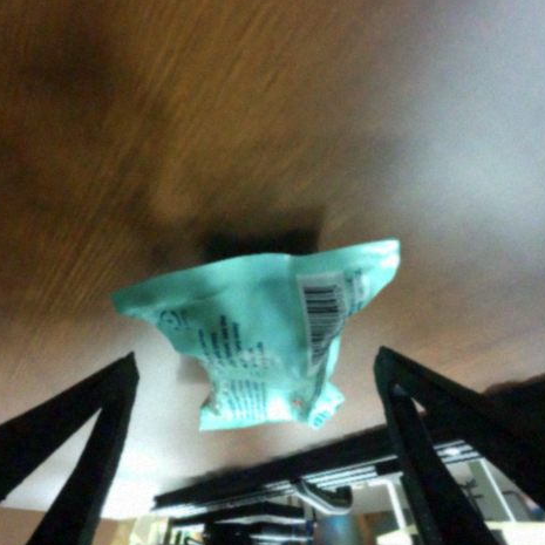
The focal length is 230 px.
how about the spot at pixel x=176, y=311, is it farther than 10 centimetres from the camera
no
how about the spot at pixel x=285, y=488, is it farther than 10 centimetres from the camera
yes
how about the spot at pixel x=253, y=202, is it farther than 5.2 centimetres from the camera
yes
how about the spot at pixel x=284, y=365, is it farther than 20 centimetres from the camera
no
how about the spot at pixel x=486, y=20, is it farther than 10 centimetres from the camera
no
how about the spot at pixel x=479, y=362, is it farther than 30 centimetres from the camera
no
